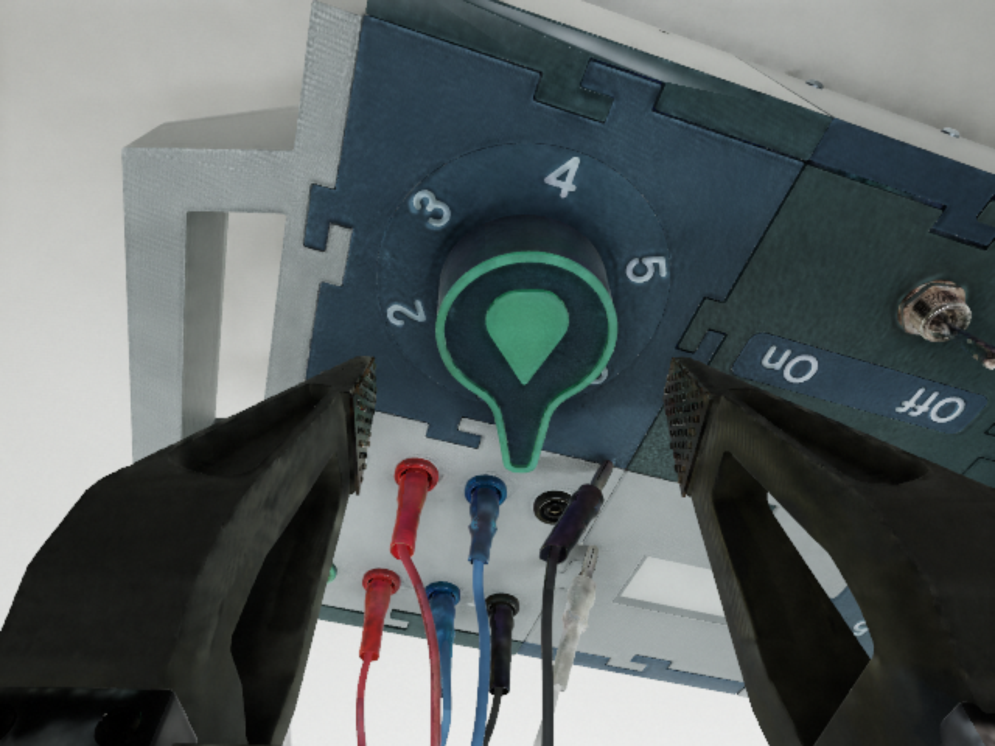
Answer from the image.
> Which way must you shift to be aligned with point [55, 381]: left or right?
To grasp point [55, 381], the jaws have to slide left.
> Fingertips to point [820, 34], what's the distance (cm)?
Measured from the fingertips, point [820, 34] is 16 centimeters away.
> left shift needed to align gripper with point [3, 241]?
Yep.
